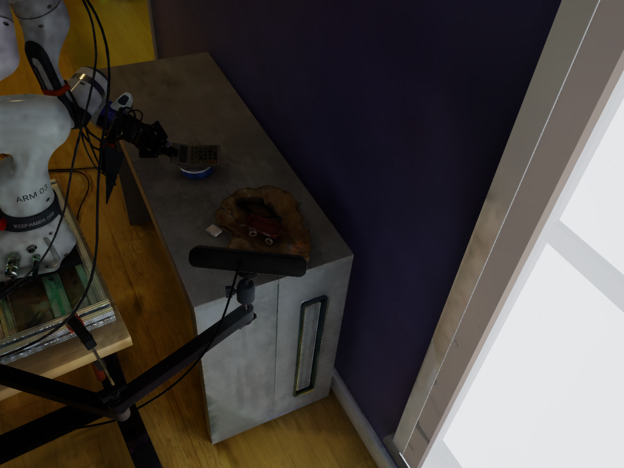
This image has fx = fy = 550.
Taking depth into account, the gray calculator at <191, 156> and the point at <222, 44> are 0.6 m apart.
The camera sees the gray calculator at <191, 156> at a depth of 1.6 m.
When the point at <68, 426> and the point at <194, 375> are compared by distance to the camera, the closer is the point at <68, 426>.
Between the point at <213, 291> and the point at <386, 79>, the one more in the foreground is the point at <386, 79>.
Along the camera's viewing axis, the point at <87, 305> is 1.2 m out.
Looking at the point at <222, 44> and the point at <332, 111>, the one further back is the point at <222, 44>.
